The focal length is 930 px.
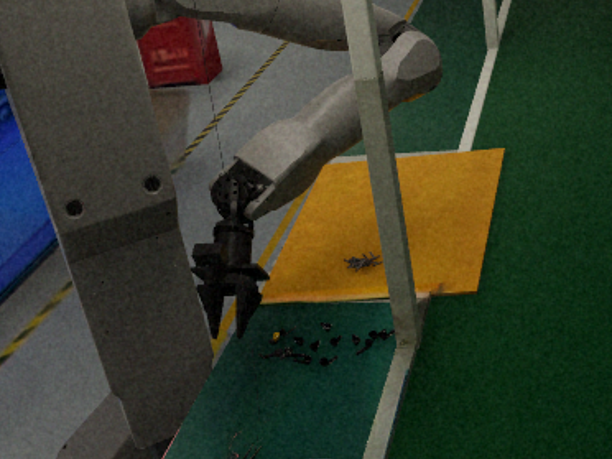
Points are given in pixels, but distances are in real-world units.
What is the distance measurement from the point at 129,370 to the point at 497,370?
0.626 metres

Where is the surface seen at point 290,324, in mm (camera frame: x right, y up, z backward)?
(-26, -163, -1599)

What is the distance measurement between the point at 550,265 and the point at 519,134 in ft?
1.998

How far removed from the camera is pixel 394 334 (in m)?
1.515

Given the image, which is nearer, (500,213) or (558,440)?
(558,440)

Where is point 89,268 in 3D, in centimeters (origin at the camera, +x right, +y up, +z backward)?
(-34.3, -6.3, -150.7)

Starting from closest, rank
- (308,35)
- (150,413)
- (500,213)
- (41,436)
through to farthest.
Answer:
(308,35) → (150,413) → (500,213) → (41,436)

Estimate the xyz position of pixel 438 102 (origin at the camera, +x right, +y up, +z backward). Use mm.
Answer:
(347, 331, -2420)

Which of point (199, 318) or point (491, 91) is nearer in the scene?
point (199, 318)

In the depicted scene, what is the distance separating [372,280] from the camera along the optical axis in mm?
1667

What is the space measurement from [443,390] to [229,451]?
1.053 ft

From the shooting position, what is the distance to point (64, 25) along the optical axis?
1.298 metres

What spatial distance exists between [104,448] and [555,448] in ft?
3.383

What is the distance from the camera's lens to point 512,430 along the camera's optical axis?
4.132 feet

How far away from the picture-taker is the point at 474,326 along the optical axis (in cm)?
149.3

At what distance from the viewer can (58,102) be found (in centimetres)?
133.3

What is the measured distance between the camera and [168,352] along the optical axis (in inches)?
63.64

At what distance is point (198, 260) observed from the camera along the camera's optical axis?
1.315m

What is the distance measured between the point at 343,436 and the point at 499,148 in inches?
38.39

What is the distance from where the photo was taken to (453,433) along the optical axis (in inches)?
50.26

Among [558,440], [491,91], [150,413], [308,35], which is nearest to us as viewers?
[558,440]

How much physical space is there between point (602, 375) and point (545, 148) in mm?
830

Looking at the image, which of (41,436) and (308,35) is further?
(41,436)
